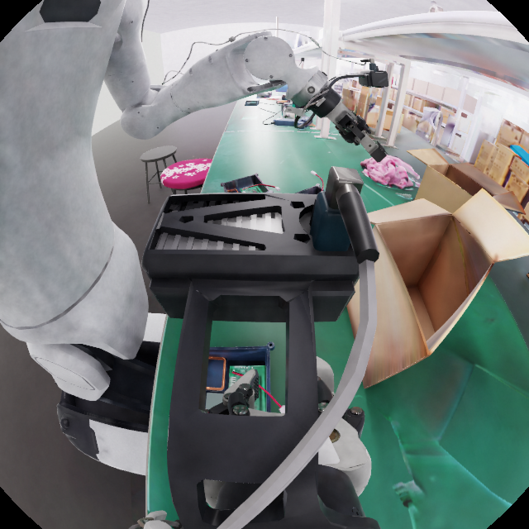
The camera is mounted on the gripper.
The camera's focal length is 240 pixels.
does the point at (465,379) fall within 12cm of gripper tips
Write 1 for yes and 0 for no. 0
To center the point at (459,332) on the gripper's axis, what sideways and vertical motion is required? 31.1cm to the right, 2.1cm down
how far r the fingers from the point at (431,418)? 22.8cm
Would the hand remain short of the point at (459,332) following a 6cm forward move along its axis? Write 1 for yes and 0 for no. 1
